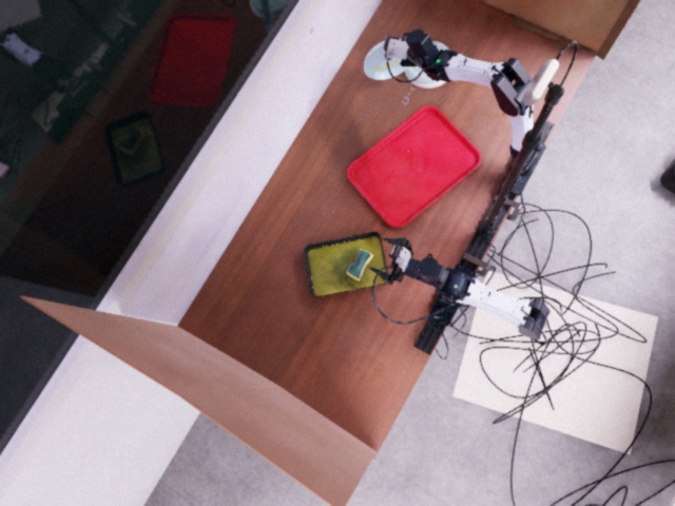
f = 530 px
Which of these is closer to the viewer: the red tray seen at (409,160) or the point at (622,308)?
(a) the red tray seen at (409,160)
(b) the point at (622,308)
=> (a) the red tray seen at (409,160)
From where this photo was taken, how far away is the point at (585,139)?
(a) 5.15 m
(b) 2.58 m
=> (b) 2.58 m
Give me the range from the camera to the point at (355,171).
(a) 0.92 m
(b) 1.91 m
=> (b) 1.91 m
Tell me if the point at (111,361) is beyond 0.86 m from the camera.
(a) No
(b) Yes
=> (b) Yes
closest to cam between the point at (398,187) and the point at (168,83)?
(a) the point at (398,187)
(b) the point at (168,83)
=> (b) the point at (168,83)
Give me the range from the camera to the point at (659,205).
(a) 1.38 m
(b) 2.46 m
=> (b) 2.46 m
